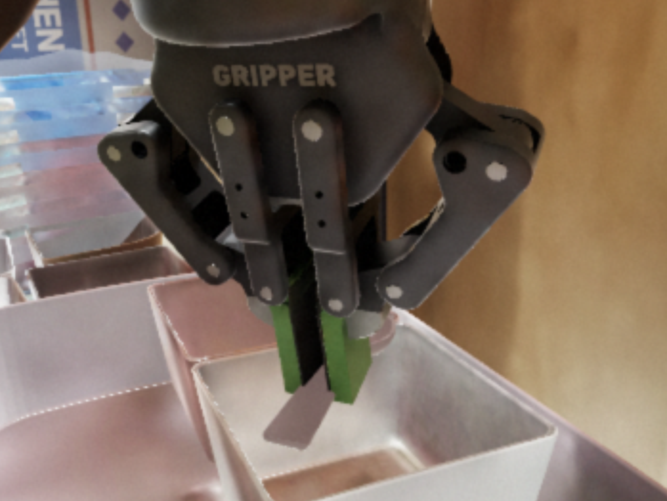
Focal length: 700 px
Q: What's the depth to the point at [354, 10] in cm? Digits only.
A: 15
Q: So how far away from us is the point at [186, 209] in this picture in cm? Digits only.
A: 22
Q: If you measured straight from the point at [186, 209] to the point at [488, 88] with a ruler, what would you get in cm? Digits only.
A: 29
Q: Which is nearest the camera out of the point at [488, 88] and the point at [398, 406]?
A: point at [398, 406]
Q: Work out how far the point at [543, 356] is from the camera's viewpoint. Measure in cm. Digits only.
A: 44
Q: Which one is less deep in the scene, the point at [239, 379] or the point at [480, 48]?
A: point at [239, 379]
